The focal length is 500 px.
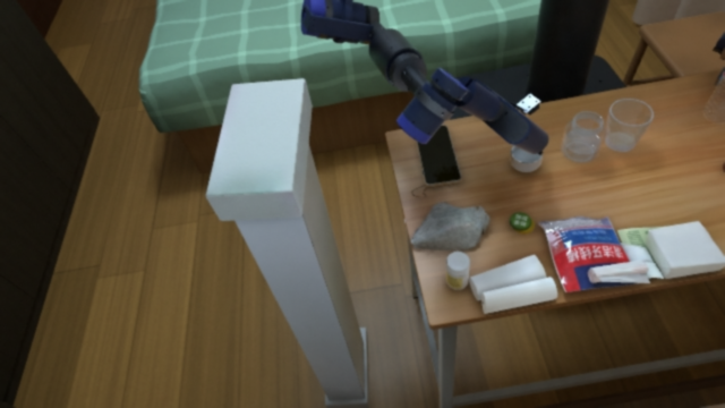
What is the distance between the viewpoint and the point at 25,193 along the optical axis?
72.90 inches

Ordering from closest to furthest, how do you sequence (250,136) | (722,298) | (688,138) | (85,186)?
1. (250,136)
2. (688,138)
3. (722,298)
4. (85,186)

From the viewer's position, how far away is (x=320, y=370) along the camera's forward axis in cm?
127.5

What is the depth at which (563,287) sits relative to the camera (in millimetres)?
845

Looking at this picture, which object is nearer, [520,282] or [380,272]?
[520,282]

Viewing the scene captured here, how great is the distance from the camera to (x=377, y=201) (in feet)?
6.48

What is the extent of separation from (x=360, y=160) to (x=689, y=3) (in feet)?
4.82

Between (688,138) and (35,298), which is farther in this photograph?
(35,298)

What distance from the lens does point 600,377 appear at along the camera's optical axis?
1.31 meters

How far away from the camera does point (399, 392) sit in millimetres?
1520

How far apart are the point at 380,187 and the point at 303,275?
1138mm

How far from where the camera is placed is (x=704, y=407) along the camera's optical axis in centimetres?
139.9

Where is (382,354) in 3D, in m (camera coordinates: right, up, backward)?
(0.063, -0.477, -1.599)

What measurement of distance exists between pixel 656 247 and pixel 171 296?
5.119 feet

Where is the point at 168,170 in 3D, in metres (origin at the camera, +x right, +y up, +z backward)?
(-0.859, 0.148, -2.224)

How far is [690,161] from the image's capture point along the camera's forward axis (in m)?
0.99

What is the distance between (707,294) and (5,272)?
228.9cm
